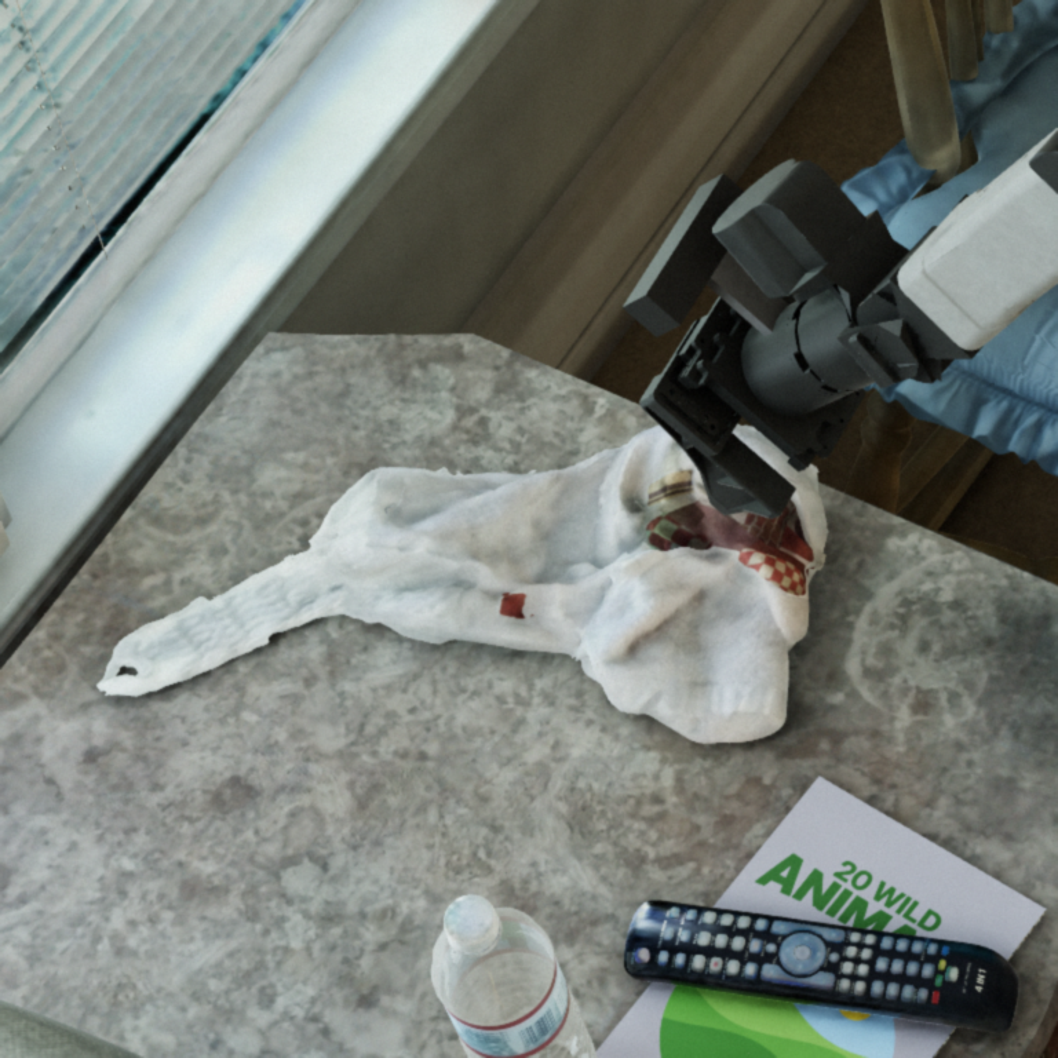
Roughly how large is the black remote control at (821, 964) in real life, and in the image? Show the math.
True size ≈ 21.6 cm
Opposite edges: (626, 936), (1019, 993)
Apparent size = √((1019 - 626)² + (993 - 936)²) = 397 px
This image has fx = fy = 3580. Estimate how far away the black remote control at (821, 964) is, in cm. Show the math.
Depth = focal length × true size / apparent size = 3580 × 21.6 / 397 = 194.8 cm
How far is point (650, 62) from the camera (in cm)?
288.3
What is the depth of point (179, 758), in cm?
210.7
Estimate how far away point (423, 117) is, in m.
2.457
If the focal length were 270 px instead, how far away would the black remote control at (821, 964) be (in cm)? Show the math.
Depth = focal length × true size / apparent size = 270 × 21.6 / 397 = 14.7 cm
